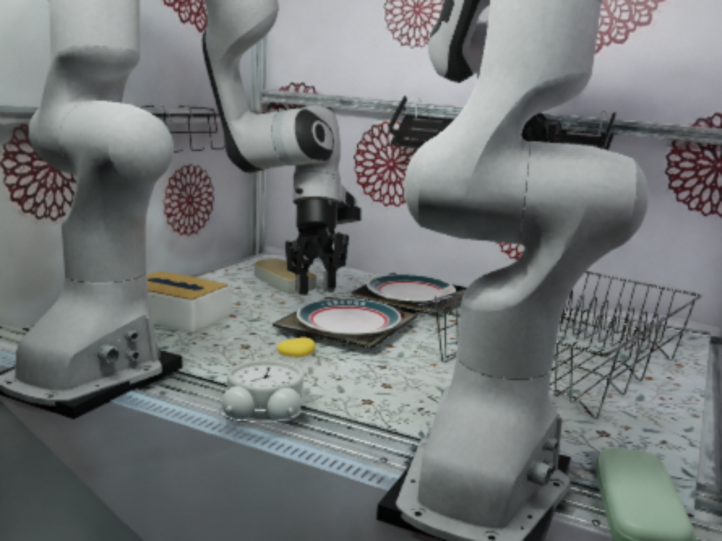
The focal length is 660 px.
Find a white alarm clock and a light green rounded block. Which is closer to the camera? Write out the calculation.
White alarm clock: at (273, 398), depth ≈ 87.1 cm
Light green rounded block: at (654, 515), depth ≈ 67.0 cm
Depths: 67.0 < 87.1
Closer: light green rounded block
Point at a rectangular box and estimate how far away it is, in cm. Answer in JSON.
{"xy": [197, 320], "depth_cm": 119.0}
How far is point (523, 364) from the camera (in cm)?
70.4
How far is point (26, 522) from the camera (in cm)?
66.0
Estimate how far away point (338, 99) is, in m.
1.612
